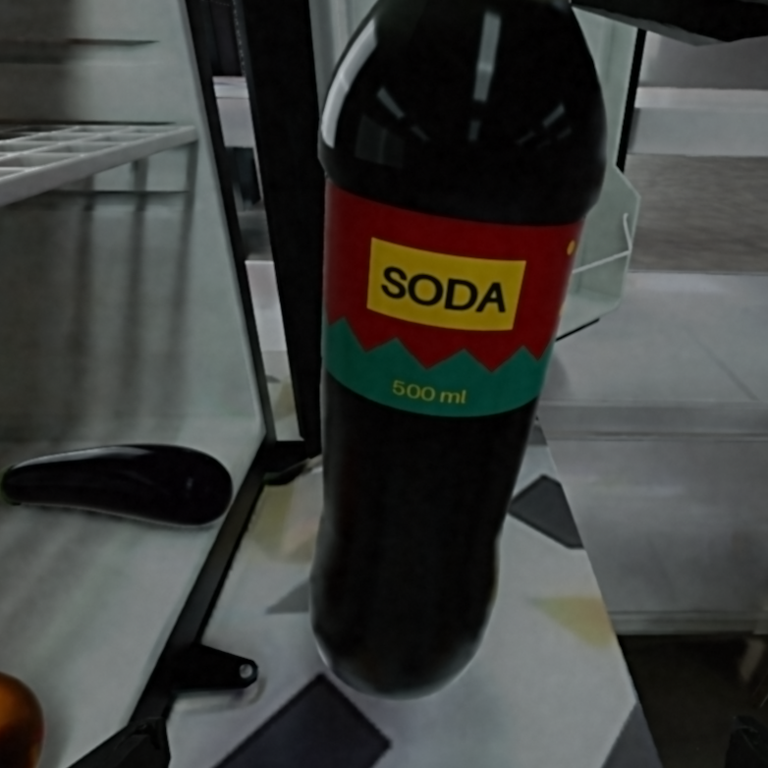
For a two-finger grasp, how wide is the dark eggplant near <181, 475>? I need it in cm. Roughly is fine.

4 cm

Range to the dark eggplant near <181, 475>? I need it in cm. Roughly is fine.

32 cm

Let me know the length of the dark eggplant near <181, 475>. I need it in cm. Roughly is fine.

14 cm

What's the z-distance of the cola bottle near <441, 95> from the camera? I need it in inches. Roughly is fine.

4 in

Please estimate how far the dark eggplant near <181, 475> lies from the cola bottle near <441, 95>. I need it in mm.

294 mm

